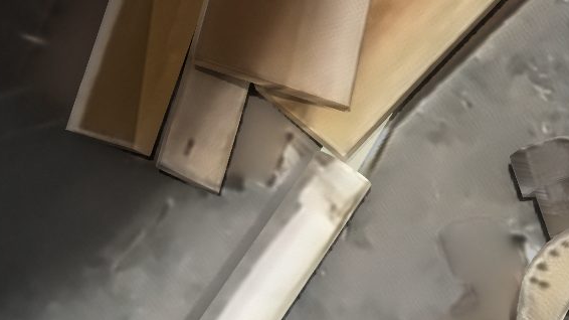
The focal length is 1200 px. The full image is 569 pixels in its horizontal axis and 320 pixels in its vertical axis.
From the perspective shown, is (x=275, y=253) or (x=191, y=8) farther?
(x=191, y=8)

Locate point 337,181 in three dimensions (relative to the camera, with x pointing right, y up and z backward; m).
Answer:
(0.025, -0.010, -0.565)

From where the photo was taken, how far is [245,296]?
54.1cm

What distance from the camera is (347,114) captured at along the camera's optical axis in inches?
22.54

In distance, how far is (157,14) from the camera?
58.8 cm

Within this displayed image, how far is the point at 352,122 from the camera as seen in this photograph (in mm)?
570

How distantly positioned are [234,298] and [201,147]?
74 millimetres

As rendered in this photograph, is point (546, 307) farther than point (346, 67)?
No

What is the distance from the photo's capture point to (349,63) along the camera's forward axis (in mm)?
574

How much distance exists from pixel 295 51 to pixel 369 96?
4.2 centimetres

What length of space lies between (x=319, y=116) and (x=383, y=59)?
4.4 centimetres

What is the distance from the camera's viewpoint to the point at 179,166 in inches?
21.99

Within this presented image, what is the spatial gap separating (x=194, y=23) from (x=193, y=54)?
26mm

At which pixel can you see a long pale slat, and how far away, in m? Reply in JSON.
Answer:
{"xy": [272, 258], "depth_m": 0.548}

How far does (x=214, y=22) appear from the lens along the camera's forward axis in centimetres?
56.7

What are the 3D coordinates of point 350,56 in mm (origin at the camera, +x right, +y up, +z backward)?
(32, 49, -576)

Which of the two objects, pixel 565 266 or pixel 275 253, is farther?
pixel 275 253

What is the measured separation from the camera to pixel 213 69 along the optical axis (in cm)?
56.5

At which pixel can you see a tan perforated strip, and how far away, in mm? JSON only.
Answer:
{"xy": [567, 265], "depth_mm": 510}
